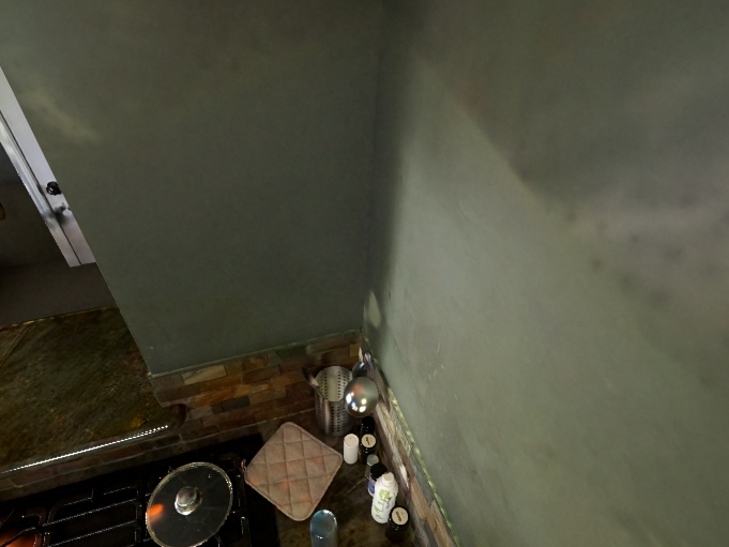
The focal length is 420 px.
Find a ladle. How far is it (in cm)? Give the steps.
Location: (355, 397)
Edge pixels: (346, 410), (374, 383)
Size in pixels = sqrt((374 - 346)^2 + (410 - 383)^2) = 39 px
True size: about 8.8 cm
Distance = focal length * true size / size in pixels = 420 * 8.8 / 39 = 94.8 cm
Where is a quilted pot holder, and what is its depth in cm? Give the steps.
Location: (306, 479)
Edge pixels: (268, 499), (311, 434)
Size in pixels = sqrt((311 - 268)^2 + (499 - 434)^2) = 78 px
True size: about 19.7 cm
Distance = focal length * true size / size in pixels = 420 * 19.7 / 78 = 106.1 cm
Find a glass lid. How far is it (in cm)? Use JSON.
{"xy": [191, 491], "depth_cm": 95.3}
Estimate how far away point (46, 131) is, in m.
0.60
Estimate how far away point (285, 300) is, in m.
0.95
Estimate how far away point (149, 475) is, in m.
1.08
